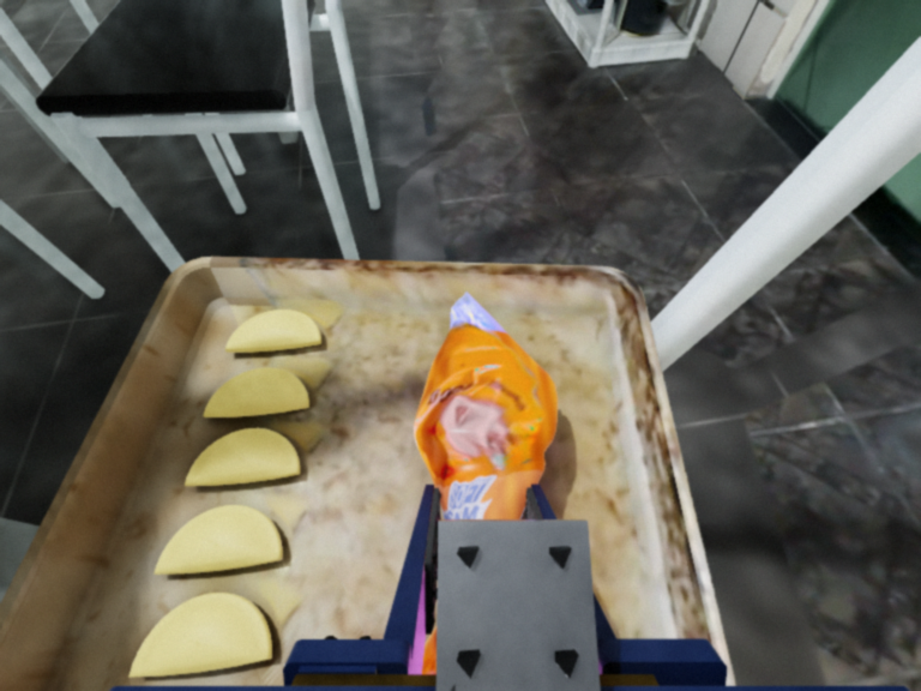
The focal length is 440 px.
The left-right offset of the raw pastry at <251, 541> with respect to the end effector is 109 mm left.
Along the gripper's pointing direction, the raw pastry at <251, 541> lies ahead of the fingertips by 19 mm.
